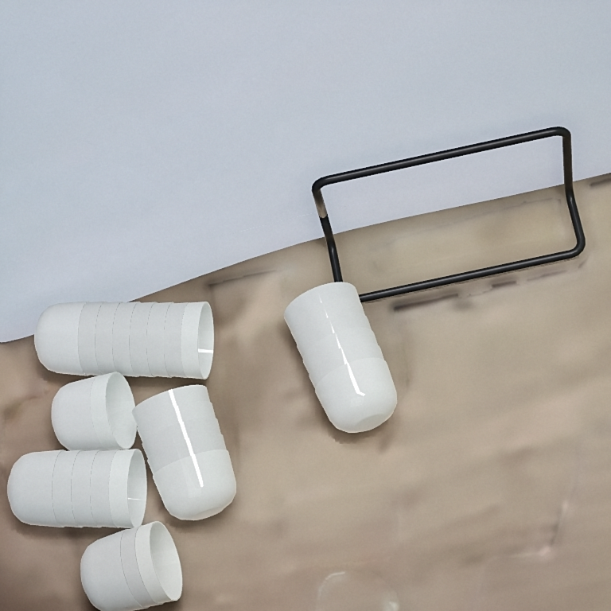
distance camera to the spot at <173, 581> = 112 centimetres
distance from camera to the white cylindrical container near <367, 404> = 112 centimetres
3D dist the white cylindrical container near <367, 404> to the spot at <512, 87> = 20 centimetres
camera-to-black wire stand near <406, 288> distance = 118 centimetres
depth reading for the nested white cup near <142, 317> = 115 centimetres
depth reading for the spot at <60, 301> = 118 centimetres
